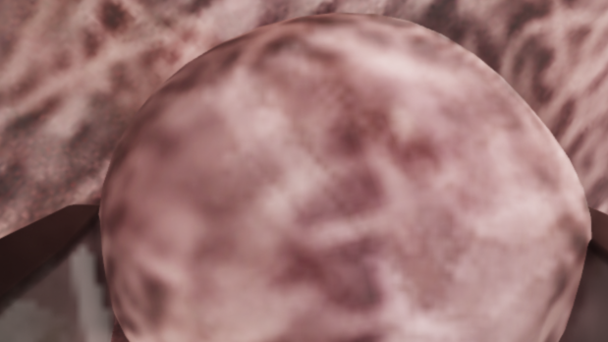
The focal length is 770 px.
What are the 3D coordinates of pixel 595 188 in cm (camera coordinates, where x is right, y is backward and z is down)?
(4.0, -10.5, 0.2)

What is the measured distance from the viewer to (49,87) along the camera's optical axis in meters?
0.094

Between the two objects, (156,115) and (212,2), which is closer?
(156,115)

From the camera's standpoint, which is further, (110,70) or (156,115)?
(110,70)

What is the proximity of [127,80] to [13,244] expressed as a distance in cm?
3.5

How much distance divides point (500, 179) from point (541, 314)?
0.045 ft

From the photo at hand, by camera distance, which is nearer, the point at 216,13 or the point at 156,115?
the point at 156,115

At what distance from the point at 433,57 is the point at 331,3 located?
3.2 centimetres

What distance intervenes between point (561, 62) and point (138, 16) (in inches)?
2.09

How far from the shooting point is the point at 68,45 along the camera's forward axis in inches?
3.60

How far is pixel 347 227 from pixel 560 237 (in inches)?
0.74

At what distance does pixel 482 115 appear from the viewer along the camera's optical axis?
0.200ft

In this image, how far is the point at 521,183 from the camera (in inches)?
2.37

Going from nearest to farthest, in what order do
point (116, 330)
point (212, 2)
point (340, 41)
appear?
point (340, 41) < point (212, 2) < point (116, 330)

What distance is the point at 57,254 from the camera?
6.2cm

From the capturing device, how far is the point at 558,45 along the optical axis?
0.098 meters

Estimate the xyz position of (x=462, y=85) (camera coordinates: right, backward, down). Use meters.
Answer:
(0.013, -0.062, -0.007)

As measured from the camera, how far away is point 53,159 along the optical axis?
0.321ft

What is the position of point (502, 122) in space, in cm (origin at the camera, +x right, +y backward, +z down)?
(1.6, -6.2, -0.4)

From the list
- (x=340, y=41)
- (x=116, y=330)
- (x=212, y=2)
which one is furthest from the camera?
(x=116, y=330)

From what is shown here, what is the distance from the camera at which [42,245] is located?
64 mm

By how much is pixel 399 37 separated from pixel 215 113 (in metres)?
0.016

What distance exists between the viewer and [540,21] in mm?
96
